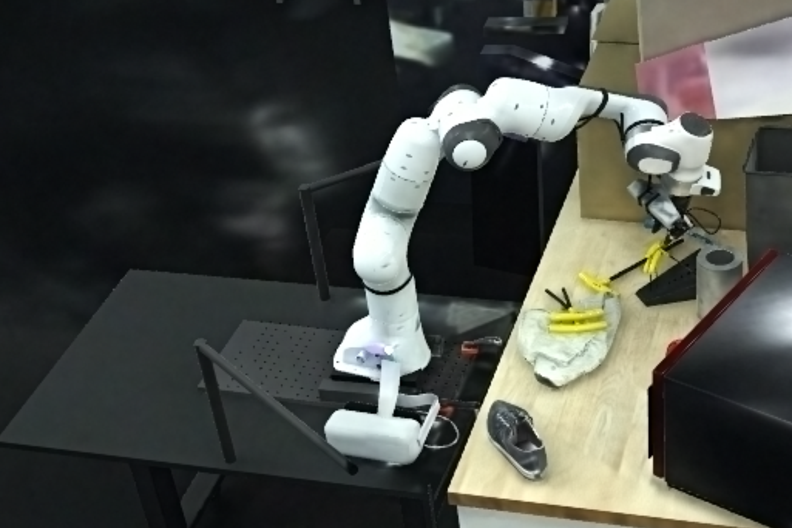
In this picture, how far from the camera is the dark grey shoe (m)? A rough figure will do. 2.9m
